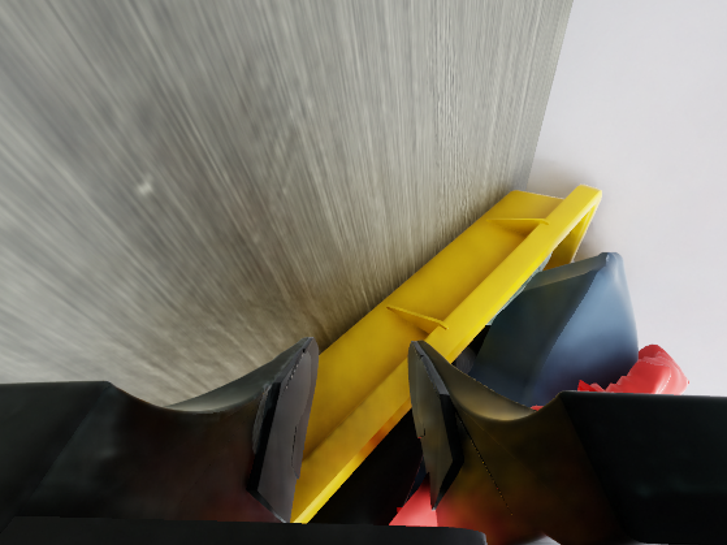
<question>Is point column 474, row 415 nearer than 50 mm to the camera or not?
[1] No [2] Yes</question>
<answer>1</answer>
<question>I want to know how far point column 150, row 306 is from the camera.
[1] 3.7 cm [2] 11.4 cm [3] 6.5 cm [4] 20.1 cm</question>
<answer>2</answer>
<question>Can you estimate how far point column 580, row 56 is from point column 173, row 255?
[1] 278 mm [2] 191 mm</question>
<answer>1</answer>
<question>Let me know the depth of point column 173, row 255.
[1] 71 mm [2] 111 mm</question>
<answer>2</answer>
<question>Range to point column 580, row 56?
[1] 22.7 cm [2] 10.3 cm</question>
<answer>1</answer>
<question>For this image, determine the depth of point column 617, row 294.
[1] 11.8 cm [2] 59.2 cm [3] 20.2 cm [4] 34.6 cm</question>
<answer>3</answer>
